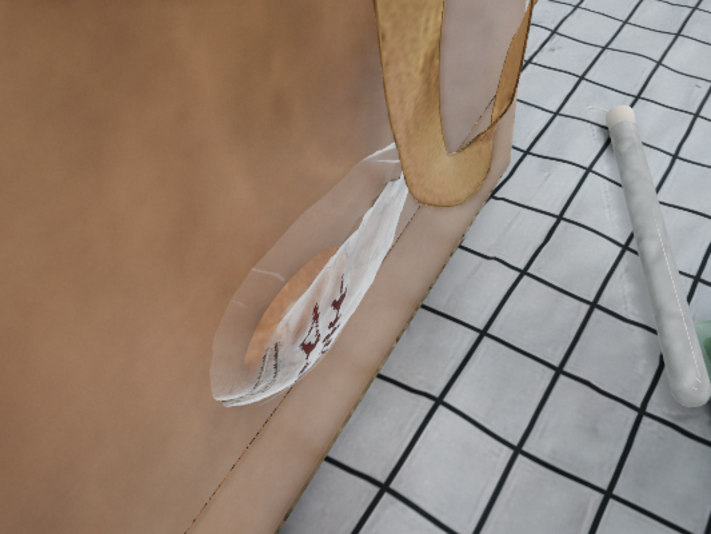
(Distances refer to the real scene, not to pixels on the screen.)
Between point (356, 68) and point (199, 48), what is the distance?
0.204 ft

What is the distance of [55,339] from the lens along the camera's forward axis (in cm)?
13.7

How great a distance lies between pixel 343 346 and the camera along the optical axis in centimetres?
29.1

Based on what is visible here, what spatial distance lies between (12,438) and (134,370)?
0.032m

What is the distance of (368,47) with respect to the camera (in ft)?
0.632

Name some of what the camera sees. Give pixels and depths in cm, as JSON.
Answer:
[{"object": "bread", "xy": [276, 299], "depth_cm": 18.4}, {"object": "clear tube", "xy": [668, 321], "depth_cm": 35.6}]

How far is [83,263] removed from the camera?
5.34 inches

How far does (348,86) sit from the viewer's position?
0.193 metres

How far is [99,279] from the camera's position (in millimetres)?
141

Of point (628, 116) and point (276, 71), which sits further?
point (628, 116)

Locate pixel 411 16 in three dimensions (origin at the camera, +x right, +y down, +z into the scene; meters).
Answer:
(0.010, -0.043, 0.132)

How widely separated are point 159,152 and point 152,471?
8.7cm

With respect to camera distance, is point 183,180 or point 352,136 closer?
point 183,180

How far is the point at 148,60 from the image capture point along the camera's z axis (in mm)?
129

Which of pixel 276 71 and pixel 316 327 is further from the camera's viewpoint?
pixel 316 327

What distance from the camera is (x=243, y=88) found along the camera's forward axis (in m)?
0.155

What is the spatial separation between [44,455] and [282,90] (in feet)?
0.293

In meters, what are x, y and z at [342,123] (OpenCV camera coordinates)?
(-0.003, -0.037, 0.200)
